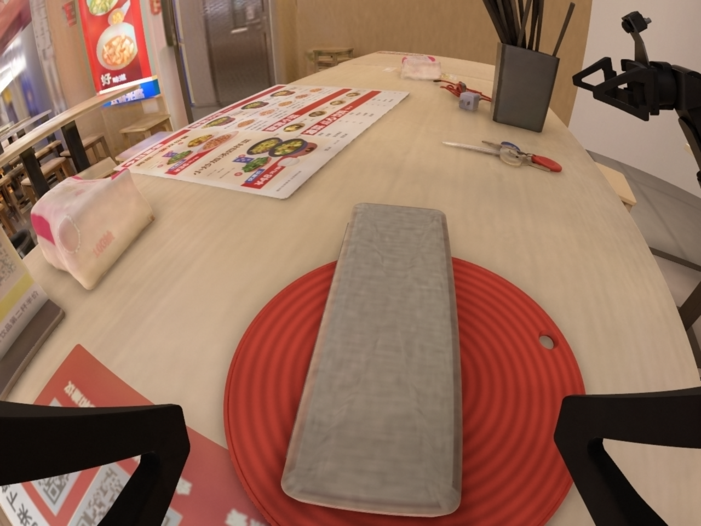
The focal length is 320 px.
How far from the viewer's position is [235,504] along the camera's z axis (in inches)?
3.78

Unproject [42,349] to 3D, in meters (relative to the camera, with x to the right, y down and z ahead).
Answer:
(-0.209, 0.059, 0.139)

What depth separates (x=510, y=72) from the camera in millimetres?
369

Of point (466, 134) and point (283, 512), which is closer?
point (283, 512)

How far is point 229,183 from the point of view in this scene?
27.9 cm

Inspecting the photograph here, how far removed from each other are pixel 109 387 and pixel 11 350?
0.111 m

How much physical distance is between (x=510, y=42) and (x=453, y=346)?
45.2 centimetres

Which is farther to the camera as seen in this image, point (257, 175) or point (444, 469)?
point (257, 175)

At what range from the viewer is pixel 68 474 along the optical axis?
0.088 meters

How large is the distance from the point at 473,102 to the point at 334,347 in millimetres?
496

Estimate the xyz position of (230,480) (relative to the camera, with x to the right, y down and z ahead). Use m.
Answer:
(-0.049, 0.089, 0.103)

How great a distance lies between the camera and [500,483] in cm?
9.7

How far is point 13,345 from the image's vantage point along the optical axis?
0.430ft

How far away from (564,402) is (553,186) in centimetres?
29.1

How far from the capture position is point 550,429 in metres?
0.111

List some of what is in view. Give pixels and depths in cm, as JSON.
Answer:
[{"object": "white tissue pack", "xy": [80, 230], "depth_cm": 16.5}, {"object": "grey glasses case", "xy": [367, 431], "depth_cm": 9.5}, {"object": "dark grey chopstick holder", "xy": [516, 93], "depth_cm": 38.8}]

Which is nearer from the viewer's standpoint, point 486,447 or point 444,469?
point 444,469

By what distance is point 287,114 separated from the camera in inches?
17.30
